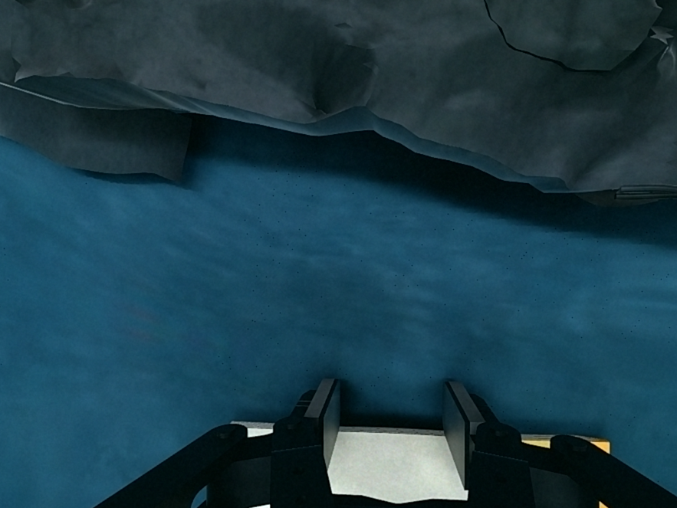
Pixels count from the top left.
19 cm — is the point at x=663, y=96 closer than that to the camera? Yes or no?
yes
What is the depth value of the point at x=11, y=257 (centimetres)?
approx. 16.9 cm
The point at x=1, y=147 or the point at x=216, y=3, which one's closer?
the point at x=216, y=3
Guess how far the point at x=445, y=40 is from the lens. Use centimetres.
approx. 8.3 cm
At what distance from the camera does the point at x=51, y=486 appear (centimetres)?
approx. 16.9 cm
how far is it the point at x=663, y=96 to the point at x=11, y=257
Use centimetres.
approx. 25.2 cm
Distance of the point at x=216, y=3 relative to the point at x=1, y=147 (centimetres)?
approx. 14.1 cm
